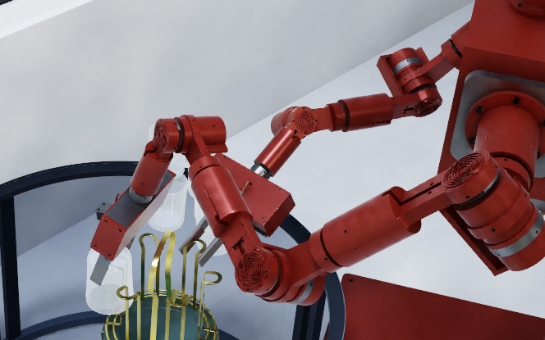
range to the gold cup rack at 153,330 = 1.95m.
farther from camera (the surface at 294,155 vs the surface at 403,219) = The surface at 294,155.
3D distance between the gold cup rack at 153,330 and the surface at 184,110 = 1.19m.
